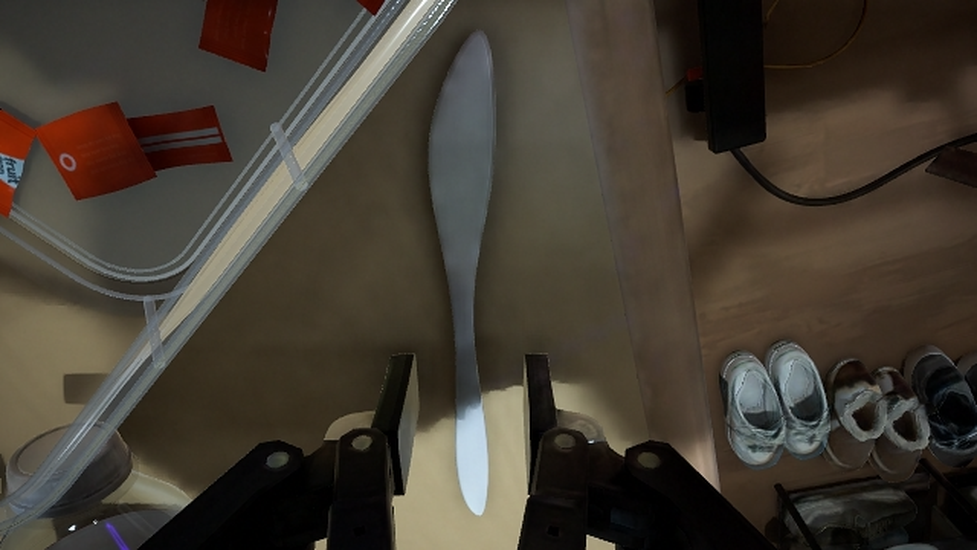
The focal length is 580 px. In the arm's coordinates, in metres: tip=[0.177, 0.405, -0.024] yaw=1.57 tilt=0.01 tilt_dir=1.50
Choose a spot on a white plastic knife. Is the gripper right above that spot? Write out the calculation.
White plastic knife: at (472, 71)
Going straight down, the gripper lands at: (470, 366)
Error right in the picture ~ 0.003 m
Error up in the picture ~ 0.091 m
Picture right, in the arm's axes = (cos(yaw), sin(yaw)) = (cos(1.57), sin(1.57)) = (0.001, 1.000)
Picture up, in the arm's axes = (-sin(yaw), cos(yaw)) = (-1.000, 0.001)
Move = error right * picture right + error up * picture up = 0.003 * (0.001, 1.000) + 0.091 * (-1.000, 0.001) = (-0.091, 0.003) m
Target = tip + move = (0.177, 0.405) + (-0.091, 0.003) = (0.086, 0.408) m
Length of the move = sqrt((-0.091)**2 + 0.003**2) = 0.091 m
Lined up (within 0.02 m)? 0.091 >= 0.02, so no
